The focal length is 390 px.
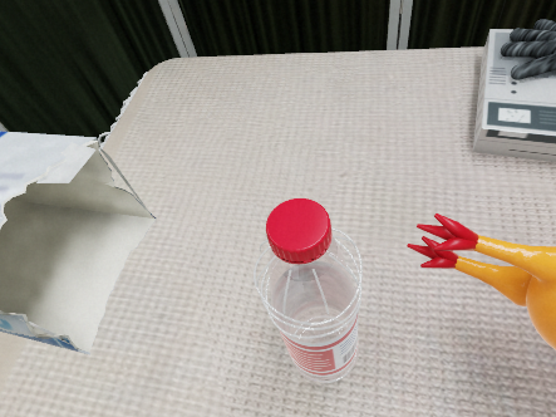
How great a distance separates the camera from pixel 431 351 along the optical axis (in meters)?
0.357

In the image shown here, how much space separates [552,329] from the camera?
240 millimetres

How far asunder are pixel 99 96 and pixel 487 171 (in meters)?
1.009

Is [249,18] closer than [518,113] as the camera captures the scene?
No

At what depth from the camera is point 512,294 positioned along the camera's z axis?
0.914 ft

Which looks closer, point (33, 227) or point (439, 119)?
point (33, 227)

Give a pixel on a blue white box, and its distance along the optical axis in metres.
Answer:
[8,239], 0.159 metres

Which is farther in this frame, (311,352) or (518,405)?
(518,405)

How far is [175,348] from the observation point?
0.397 m

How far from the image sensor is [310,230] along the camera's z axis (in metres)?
0.192

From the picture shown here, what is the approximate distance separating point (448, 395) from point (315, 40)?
921 millimetres

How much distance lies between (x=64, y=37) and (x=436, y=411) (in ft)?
3.539

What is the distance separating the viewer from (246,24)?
104.7 centimetres

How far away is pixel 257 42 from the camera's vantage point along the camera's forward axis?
1.080m

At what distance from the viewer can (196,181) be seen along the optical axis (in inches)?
20.93

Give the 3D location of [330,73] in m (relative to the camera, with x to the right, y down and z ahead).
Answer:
(0.084, -0.215, 0.623)

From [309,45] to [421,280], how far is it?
0.827 meters

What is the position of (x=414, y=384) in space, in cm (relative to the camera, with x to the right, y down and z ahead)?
(12.2, 15.8, 34.3)

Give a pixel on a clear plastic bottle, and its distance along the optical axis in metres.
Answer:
(330,308), 0.230 metres
